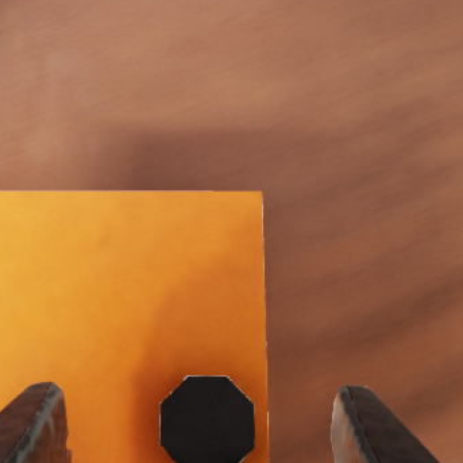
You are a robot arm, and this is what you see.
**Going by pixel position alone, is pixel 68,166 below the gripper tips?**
No.

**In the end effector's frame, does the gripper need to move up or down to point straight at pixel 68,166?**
Move down.

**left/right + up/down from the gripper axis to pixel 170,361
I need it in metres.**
The gripper should go 0.005 metres to the left and 0.013 metres down.

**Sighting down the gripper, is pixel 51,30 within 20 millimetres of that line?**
No

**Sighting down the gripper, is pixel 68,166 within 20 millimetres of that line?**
No

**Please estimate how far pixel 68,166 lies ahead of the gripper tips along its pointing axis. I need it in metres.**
Still 0.113 metres.

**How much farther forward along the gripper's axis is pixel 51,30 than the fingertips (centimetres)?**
About 14.9 centimetres, forward only.

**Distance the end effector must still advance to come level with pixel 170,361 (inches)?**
1.1 inches ahead.

